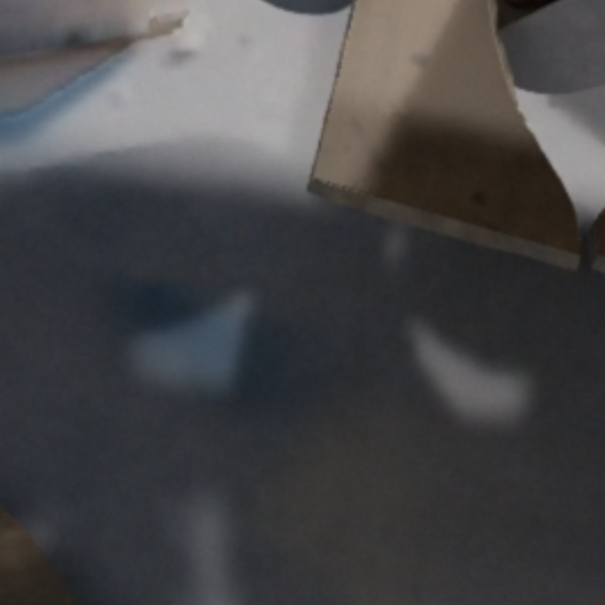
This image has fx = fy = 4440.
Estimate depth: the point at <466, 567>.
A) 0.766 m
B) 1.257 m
A
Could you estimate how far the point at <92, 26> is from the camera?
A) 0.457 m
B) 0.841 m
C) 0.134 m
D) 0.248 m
B
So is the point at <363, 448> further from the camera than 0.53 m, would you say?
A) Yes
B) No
A
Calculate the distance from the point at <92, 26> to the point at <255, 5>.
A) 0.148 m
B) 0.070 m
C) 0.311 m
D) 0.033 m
D
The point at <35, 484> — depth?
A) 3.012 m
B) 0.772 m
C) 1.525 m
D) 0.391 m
B
